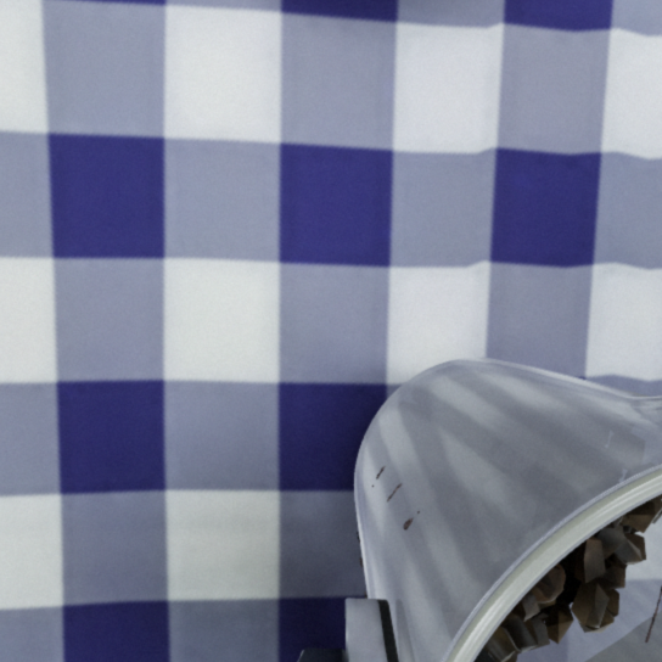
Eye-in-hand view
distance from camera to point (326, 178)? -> About 173 millimetres.
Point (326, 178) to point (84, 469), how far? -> The distance is about 139 millimetres.
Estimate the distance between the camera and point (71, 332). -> It's about 174 millimetres away.
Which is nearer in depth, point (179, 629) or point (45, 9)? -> Point (45, 9) is nearer the lens.
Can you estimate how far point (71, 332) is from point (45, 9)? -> About 110 millimetres apart.
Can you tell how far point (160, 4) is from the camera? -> The camera is 160 millimetres from point (160, 4).
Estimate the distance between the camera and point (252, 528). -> Around 190 millimetres.
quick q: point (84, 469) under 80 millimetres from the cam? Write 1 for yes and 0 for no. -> 0
